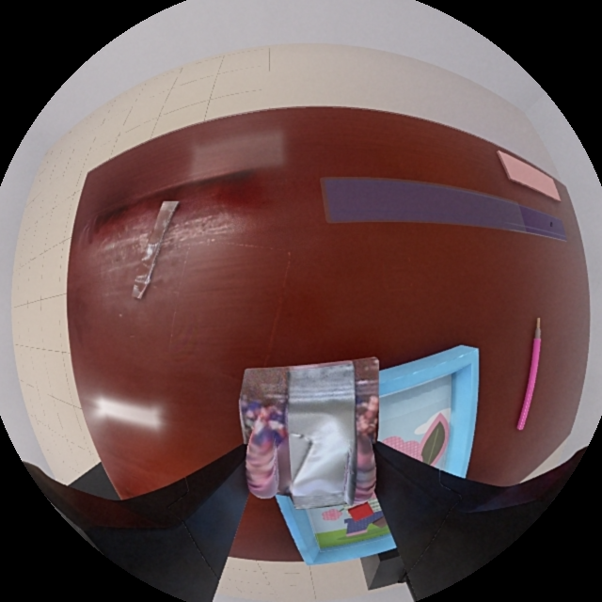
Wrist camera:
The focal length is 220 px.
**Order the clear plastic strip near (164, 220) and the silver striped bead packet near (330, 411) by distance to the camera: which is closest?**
The silver striped bead packet is the nearer one.

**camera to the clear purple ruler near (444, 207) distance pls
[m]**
Its depth is about 0.121 metres.

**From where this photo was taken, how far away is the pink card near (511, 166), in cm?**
Its depth is about 12.4 centimetres.

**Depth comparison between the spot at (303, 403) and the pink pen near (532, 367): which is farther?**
The pink pen near (532, 367), by depth.

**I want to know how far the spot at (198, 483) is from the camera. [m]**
Roughly 0.040 metres from the viewpoint.

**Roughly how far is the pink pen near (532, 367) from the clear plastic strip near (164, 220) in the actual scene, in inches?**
About 12.7 inches.

